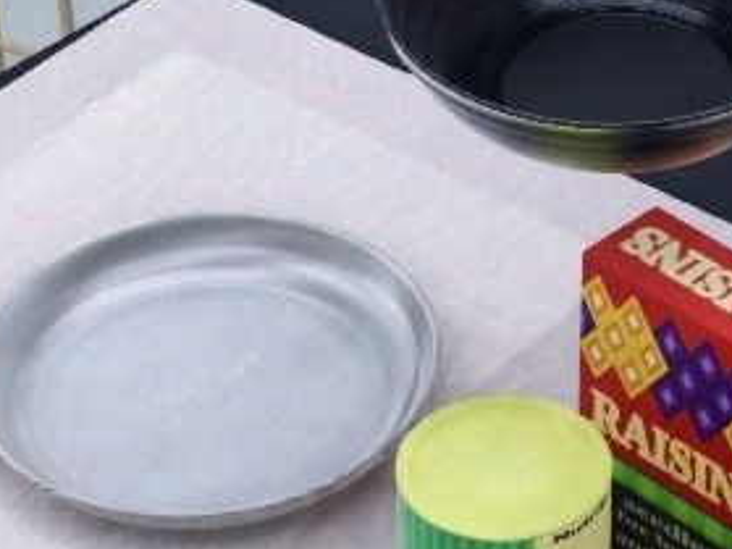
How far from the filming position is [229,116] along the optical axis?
1.263m

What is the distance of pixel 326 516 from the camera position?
3.540 feet

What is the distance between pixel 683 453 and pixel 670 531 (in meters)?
0.035

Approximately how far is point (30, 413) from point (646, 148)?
0.331 m

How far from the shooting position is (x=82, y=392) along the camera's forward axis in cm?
113.3

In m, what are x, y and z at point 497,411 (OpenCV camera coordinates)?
(0.040, 0.041, 0.971)

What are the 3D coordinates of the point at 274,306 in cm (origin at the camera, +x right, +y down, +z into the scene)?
(-3.3, 1.1, 116.6)

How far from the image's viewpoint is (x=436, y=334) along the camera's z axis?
1.118 meters

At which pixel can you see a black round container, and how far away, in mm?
(539, 22), 963 mm

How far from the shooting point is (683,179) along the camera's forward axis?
122.1cm

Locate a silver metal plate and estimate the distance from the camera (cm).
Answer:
(326, 345), 114.7 cm

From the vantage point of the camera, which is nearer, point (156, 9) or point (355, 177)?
point (355, 177)

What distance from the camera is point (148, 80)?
1.285m

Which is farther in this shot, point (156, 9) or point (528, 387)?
point (156, 9)

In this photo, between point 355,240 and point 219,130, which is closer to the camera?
point 355,240

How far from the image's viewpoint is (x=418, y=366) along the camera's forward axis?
3.690 feet

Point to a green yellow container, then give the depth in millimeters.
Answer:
(502,479), 947 millimeters

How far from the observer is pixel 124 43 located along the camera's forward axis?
1.306 metres

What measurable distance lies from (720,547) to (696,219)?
0.723ft

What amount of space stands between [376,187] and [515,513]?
30.7cm
